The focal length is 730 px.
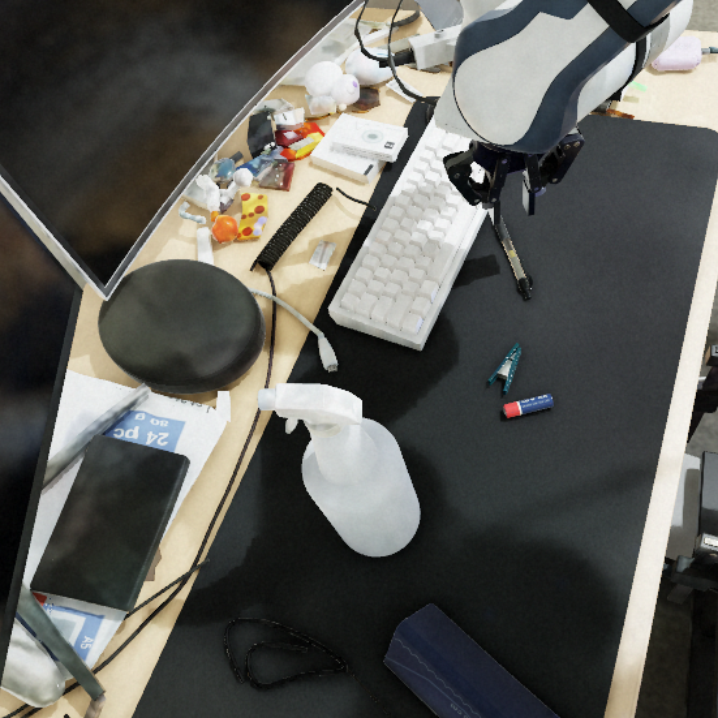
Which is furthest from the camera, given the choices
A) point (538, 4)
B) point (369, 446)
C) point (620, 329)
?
point (620, 329)

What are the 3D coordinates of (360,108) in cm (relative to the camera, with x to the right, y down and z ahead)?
(0.2, -35.9, 103.7)

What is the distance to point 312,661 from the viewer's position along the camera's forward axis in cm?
69.2

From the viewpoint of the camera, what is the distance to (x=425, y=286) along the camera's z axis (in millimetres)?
836

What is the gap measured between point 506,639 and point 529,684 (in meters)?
0.041

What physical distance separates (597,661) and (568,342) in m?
0.324

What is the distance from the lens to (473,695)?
60.2cm

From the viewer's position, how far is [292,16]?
0.926 meters

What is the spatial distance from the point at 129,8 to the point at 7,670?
669 mm

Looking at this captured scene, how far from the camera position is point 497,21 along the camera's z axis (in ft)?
1.475

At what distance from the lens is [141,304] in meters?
0.864

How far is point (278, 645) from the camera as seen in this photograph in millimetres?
699

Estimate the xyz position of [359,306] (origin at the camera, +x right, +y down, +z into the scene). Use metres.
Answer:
(0.000, -0.060, 0.829)

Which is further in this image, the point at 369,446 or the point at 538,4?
the point at 369,446

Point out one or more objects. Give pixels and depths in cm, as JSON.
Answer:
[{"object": "spray bottle", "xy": [383, 511], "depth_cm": 61.5}, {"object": "black oval disc", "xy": [188, 309], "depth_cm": 85.0}, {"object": "black rectangular slab", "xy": [110, 480], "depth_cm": 77.0}, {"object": "coiled cable", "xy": [323, 194], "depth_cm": 95.0}, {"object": "pen", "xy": [517, 266], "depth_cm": 84.9}]

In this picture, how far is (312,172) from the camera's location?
0.999 m

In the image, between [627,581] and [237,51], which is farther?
[237,51]

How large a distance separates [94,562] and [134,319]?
0.281 metres
